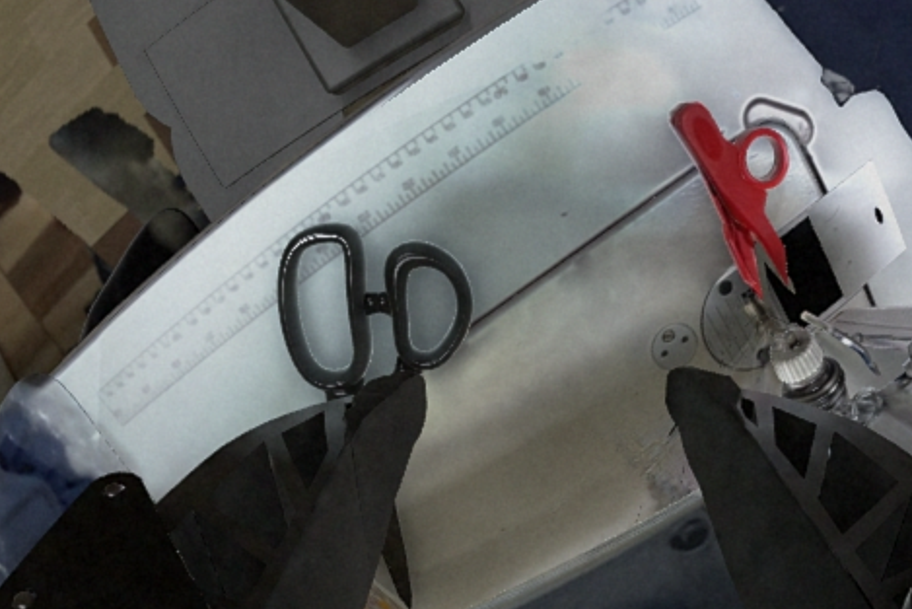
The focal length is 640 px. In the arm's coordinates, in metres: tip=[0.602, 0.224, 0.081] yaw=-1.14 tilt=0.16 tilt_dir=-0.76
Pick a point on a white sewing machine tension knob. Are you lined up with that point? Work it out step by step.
White sewing machine tension knob: pixel (788, 364)
Going straight down, the gripper lands at: (470, 239)
Gap right in the image ≈ 0.087 m
Gap up in the image ≈ -0.018 m
Image right, in the arm's axes = (cos(yaw), sin(yaw)) = (cos(-1.14), sin(-1.14)) = (0.418, -0.909)
Image up, in the arm's axes = (-sin(yaw), cos(yaw)) = (0.909, 0.418)
Move = gap right × image right + gap up × image up = 0.087 × (0.418, -0.909) + (-0.018) × (0.909, 0.418) = (0.020, -0.087) m
Target = tip + move = (0.602, 0.224) + (0.020, -0.087) = (0.622, 0.137) m
Length of the move = √(0.020² + (-0.087)²) = 0.089 m
Lined up (within 0.02 m)? 0.089 ≥ 0.02, so no
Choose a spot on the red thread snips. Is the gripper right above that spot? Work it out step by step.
Red thread snips: pixel (726, 158)
Going straight down, the gripper lands at: (470, 239)
Gap right in the image ≈ 0.122 m
Gap up in the image ≈ 0.036 m
Image right, in the arm's axes = (cos(yaw), sin(yaw)) = (cos(-1.14), sin(-1.14)) = (0.418, -0.909)
Image up, in the arm's axes = (-sin(yaw), cos(yaw)) = (0.909, 0.418)
Move = gap right × image right + gap up × image up = 0.122 × (0.418, -0.909) + 0.036 × (0.909, 0.418) = (0.084, -0.096) m
Target = tip + move = (0.602, 0.224) + (0.084, -0.096) = (0.686, 0.128) m
Length of the move = √(0.084² + (-0.096)²) = 0.128 m
Lined up (within 0.02 m)? 0.128 ≥ 0.02, so no
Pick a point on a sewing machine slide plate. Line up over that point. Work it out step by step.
Sewing machine slide plate: pixel (841, 222)
Going straight down, the gripper lands at: (470, 239)
Gap right in the image ≈ 0.202 m
Gap up in the image ≈ -0.001 m
Image right, in the arm's axes = (cos(yaw), sin(yaw)) = (cos(-1.14), sin(-1.14)) = (0.418, -0.909)
Image up, in the arm's axes = (-sin(yaw), cos(yaw)) = (0.909, 0.418)
Move = gap right × image right + gap up × image up = 0.202 × (0.418, -0.909) + (-0.001) × (0.909, 0.418) = (0.084, -0.184) m
Target = tip + move = (0.602, 0.224) + (0.084, -0.184) = (0.686, 0.040) m
Length of the move = √(0.084² + (-0.184)²) = 0.202 m
Already lined up (within 0.02 m)? 0.202 ≥ 0.02, so no
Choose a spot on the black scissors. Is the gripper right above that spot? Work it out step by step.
Black scissors: pixel (350, 380)
Going straight down, the gripper lands at: (470, 239)
Gap right in the image ≈ -0.061 m
Gap up in the image ≈ -0.060 m
Image right, in the arm's axes = (cos(yaw), sin(yaw)) = (cos(-1.14), sin(-1.14)) = (0.418, -0.909)
Image up, in the arm's axes = (-sin(yaw), cos(yaw)) = (0.909, 0.418)
Move = gap right × image right + gap up × image up = -0.061 × (0.418, -0.909) + (-0.060) × (0.909, 0.418) = (-0.080, 0.030) m
Target = tip + move = (0.602, 0.224) + (-0.080, 0.030) = (0.522, 0.254) m
Length of the move = √((-0.080)² + 0.030²) = 0.085 m
Lined up (within 0.02 m)? 0.085 ≥ 0.02, so no
